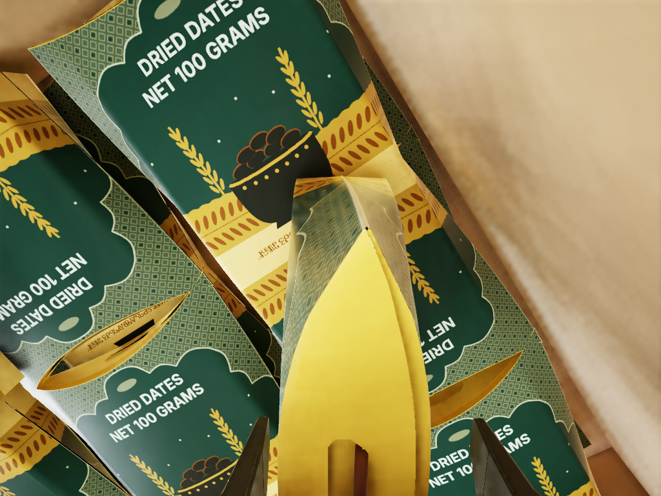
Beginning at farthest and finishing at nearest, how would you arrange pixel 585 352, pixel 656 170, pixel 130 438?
pixel 130 438, pixel 585 352, pixel 656 170

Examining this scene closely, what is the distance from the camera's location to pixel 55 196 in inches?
8.65

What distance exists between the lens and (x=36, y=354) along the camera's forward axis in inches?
9.96

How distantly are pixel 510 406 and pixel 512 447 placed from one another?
2.8cm

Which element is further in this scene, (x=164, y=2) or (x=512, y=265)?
(x=512, y=265)

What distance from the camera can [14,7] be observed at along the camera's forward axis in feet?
0.635

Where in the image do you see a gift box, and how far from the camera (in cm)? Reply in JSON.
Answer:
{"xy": [371, 342], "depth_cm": 8.7}

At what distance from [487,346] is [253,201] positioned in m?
0.155

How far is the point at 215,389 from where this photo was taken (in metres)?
0.259

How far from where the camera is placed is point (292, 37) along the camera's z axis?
0.646 ft

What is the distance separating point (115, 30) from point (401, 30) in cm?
12.8

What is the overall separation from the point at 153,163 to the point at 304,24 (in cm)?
9.6

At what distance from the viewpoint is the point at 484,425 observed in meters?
0.130

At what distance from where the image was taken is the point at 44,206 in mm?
220

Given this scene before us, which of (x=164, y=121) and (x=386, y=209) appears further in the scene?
(x=164, y=121)

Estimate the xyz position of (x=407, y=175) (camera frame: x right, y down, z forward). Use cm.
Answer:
(3.7, -3.5, 21.5)

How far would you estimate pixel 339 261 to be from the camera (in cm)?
7.8

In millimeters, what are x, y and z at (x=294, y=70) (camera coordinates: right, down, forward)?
(-16, -80, 200)
